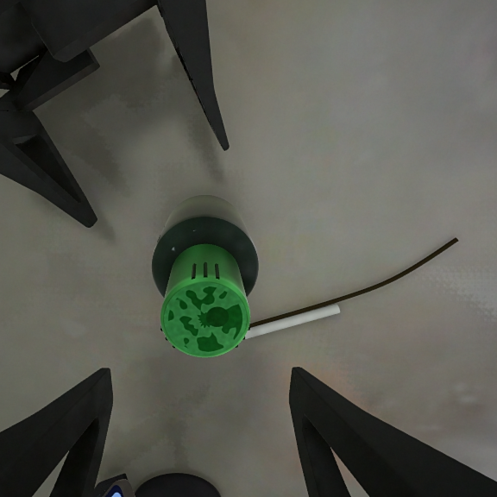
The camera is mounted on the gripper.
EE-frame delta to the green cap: Right: 0.0 inches / up: 0.8 inches / forward: 1.1 inches
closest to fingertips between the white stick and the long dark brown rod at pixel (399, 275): The white stick
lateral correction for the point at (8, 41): Left
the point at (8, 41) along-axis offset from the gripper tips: 3.9 inches
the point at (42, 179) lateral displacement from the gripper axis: Left: 3.2 inches
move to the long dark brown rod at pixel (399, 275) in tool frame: Right: 6.3 inches / down: 1.3 inches / forward: 6.2 inches
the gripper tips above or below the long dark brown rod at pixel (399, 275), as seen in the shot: Below
